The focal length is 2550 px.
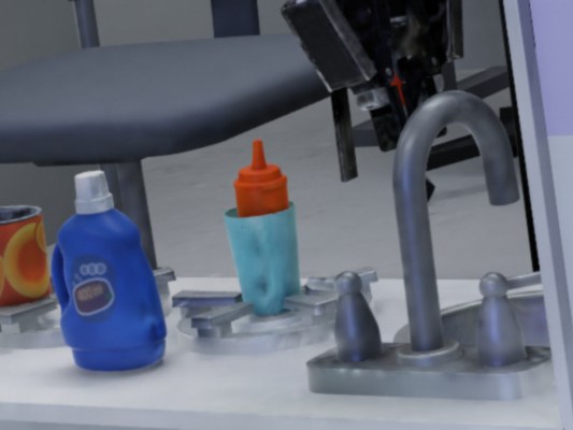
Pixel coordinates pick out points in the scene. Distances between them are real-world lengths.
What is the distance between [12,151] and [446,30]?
46.56 inches

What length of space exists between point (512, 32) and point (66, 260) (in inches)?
16.56

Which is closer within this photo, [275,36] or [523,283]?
[523,283]

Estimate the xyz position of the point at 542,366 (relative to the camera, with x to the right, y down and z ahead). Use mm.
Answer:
(145, 86, 1452)

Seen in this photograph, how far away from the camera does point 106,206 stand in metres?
1.632

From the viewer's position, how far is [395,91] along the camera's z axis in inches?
59.91

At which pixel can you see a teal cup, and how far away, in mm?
(273, 251), 1667 mm

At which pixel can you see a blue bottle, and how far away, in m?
(104, 266), 1.623 m

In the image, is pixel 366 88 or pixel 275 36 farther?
pixel 275 36

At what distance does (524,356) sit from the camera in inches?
57.75

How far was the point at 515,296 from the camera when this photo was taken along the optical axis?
167.2 centimetres

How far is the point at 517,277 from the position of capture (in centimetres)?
146.4

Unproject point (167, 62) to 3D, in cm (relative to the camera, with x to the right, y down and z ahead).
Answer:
(-13.4, -17.0, 285.8)

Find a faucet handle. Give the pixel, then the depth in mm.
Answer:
(353,334), 1515 mm

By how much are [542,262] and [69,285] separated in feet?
1.296

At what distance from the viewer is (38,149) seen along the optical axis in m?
2.665

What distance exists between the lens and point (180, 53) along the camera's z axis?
9.599 feet

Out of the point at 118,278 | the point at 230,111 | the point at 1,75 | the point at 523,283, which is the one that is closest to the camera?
the point at 523,283

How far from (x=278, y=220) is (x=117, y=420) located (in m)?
0.189

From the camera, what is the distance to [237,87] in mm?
2659
